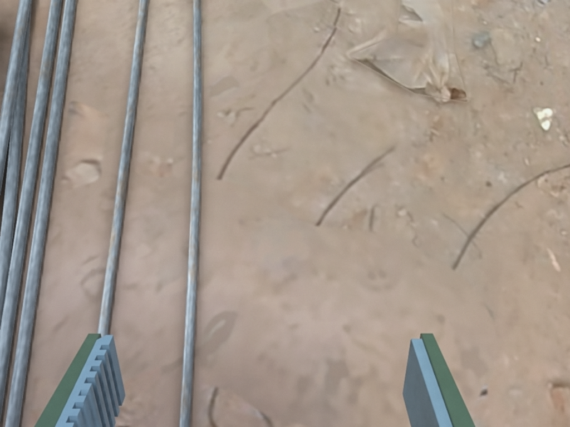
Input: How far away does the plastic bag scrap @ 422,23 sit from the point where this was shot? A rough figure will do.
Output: 51 cm
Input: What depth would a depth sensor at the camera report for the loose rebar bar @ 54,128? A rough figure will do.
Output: 46 cm
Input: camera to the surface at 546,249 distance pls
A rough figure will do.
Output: 44 cm
